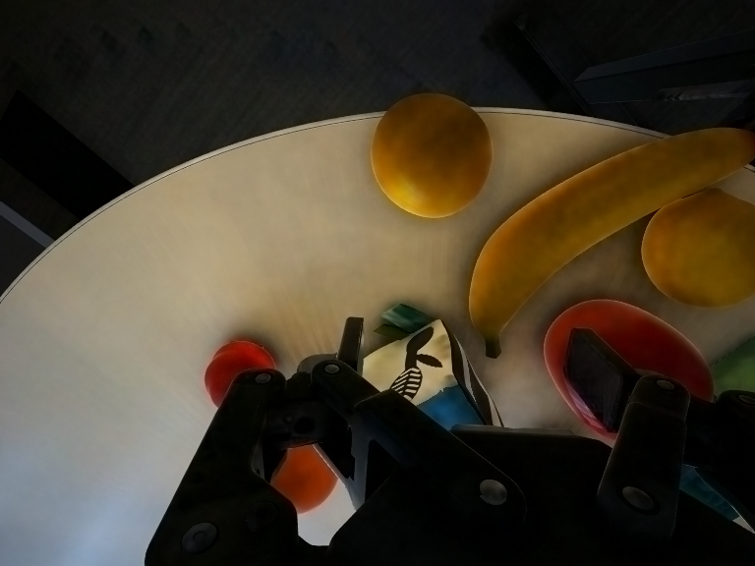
- Does the extended centerline of the gripper come within 0.04 m of the yellow banana at column 556, row 211?
= no
- Distance from the jaw tips to the yellow orange fruit at column 442, row 167 along the approach axis? Use m.
= 0.031
- wrist camera: gripper needs up or down to point at the yellow orange fruit at column 442, row 167?
= up
- The yellow orange fruit at column 442, row 167, left or right of the fingertips, and how much? Use m. Use signs: + is right.
= -0.007
- how far should the hand go to the side and up or down to be in front of point column 376, row 161
Use m. Use signs: + is right and up.
= [-0.038, 0.068]
- How much lateral travel brings the tool tip in line with point column 242, row 201? Use m. Use signs: + is right.
= -0.121
- State the up/down offset of point column 242, row 201 from the gripper's pointing line in the end effector's frame. Use m. Count up as positive.
= 0.042
- Teleop check — nudging the hand 0.1 m forward, would it still be short of the yellow banana at column 556, row 211?
= no
